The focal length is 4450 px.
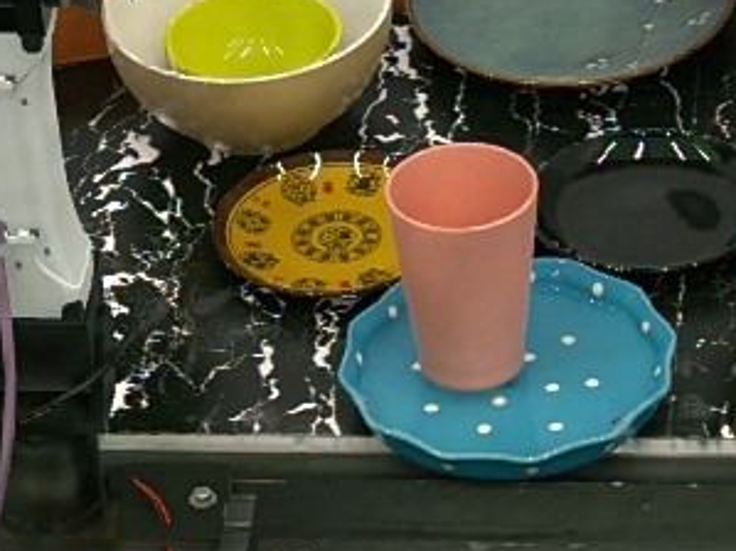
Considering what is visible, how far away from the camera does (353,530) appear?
2.529 m

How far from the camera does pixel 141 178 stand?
2829mm

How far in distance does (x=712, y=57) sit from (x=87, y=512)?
0.609 meters

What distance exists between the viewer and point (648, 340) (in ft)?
8.646

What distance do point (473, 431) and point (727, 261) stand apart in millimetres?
230

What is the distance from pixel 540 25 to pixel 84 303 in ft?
1.893

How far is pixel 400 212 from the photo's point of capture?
8.327ft

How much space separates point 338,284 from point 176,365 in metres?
0.118

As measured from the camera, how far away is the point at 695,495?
2.536 metres

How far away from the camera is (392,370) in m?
2.634

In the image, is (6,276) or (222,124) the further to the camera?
(222,124)

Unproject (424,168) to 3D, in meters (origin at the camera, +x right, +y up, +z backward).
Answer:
(0.033, 0.062, -2.590)

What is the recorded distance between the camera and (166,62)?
288.8 cm

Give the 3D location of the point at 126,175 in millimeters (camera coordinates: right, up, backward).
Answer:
(-154, 64, -2832)

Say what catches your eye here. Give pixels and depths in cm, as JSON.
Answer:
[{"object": "pink cup", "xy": [471, 264], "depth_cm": 253.8}, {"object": "blue dotted plate", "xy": [525, 419], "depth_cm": 258.9}]

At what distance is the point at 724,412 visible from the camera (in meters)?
2.600
